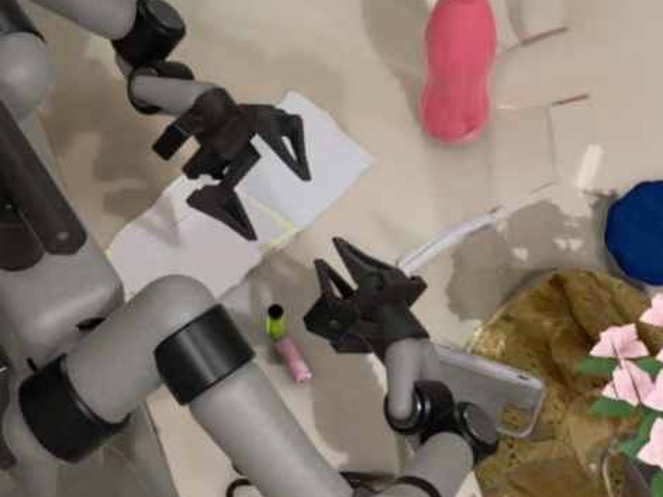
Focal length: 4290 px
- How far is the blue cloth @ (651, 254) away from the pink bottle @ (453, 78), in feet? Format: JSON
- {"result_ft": 0.9}
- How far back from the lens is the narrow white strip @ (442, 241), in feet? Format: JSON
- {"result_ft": 15.3}
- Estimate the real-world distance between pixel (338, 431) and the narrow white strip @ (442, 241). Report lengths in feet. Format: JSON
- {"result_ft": 0.8}
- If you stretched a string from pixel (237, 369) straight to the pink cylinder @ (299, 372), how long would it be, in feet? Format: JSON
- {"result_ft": 1.8}
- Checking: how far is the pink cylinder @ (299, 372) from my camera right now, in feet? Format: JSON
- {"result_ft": 15.0}
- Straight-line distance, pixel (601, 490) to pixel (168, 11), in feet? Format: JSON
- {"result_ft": 2.2}
